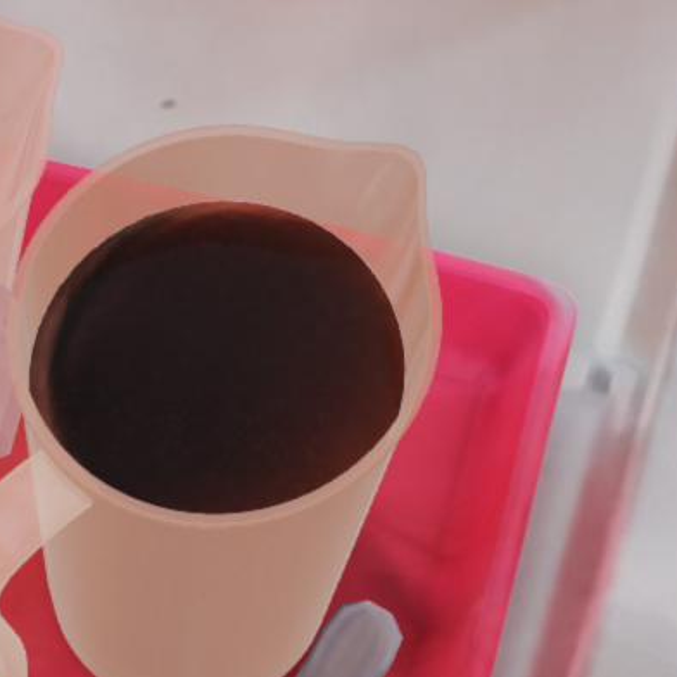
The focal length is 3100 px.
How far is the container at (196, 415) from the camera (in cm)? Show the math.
Physical size ≈ 10.1 cm
Endpoints: (7, 363), (386, 468)
Apparent size = √((386 − 7)² + (468 − 363)²) = 393 px
Depth = focal length × physical size ÷ apparent size = 3100 × 10.1 ÷ 393 = 79.7 cm
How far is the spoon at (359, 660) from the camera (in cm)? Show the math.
Physical size ≈ 1.9 cm
Endpoints: (317, 637), (384, 674)
Apparent size = √((384 − 317)² + (674 − 637)²) = 77 px
Depth = focal length × physical size ÷ apparent size = 3100 × 1.9 ÷ 77 = 76.5 cm
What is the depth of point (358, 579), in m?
0.961
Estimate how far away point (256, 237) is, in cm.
85.0
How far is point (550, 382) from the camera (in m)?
0.950
